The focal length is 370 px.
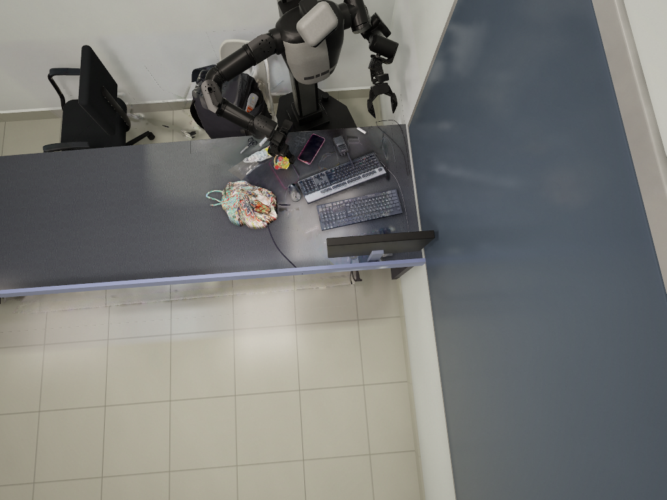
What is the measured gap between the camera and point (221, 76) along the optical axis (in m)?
1.64

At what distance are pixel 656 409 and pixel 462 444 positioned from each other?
1.07 m

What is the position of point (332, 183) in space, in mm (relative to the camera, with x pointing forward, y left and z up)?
(2016, 5, 360)

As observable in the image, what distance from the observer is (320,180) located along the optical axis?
2040 mm

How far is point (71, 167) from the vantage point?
2.08m

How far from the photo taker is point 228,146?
2.10m

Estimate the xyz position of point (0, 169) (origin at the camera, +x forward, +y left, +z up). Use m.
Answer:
(2.074, 1.843, 0.446)

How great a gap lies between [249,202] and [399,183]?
81.8 centimetres

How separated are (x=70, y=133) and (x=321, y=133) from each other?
172.3cm

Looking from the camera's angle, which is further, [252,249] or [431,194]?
[252,249]

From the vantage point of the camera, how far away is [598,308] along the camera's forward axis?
68.3 centimetres

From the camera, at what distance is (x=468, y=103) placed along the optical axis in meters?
1.19

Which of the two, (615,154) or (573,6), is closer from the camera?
(615,154)

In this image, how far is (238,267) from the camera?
1.97m

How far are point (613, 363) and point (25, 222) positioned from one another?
2.57 metres

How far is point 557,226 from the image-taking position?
783mm

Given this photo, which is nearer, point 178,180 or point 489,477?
point 489,477
